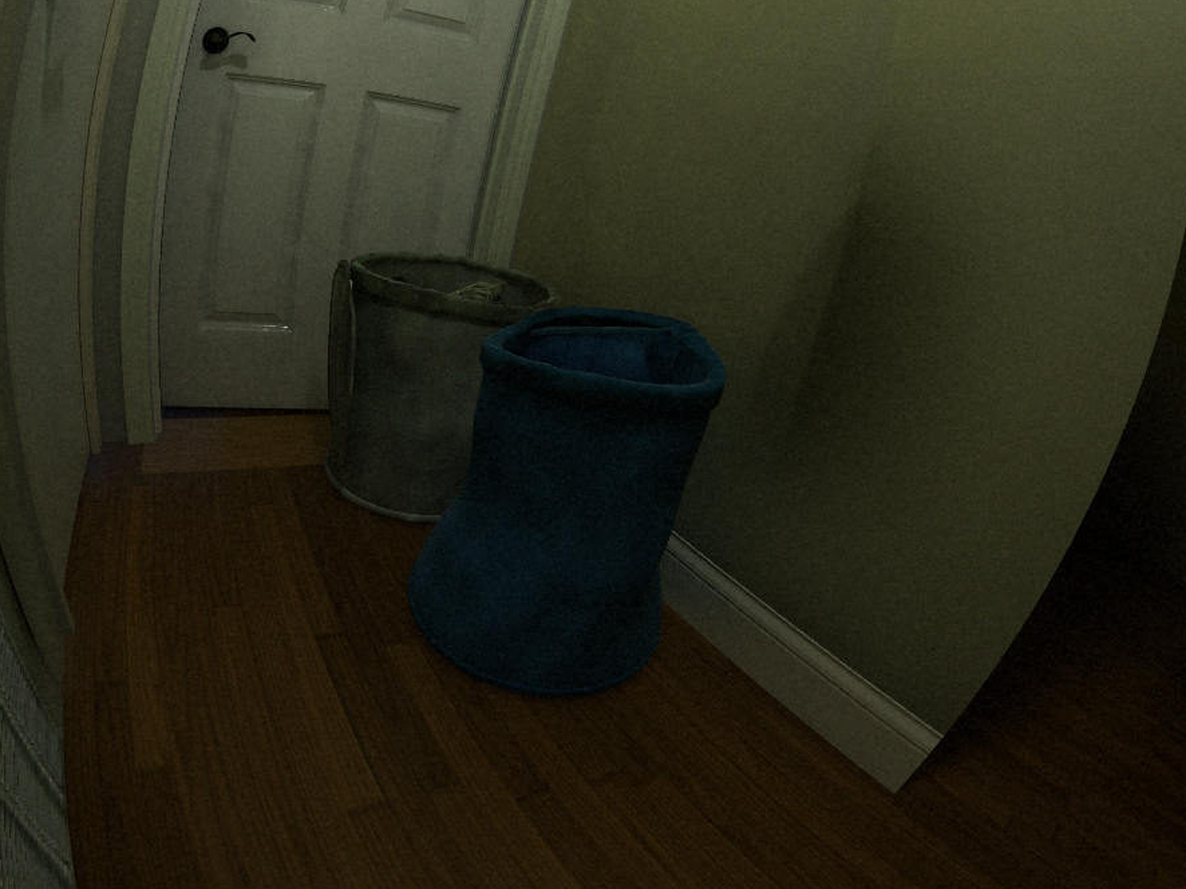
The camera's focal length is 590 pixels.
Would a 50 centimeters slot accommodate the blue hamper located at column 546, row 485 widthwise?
yes
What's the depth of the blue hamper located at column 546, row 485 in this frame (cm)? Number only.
72.3
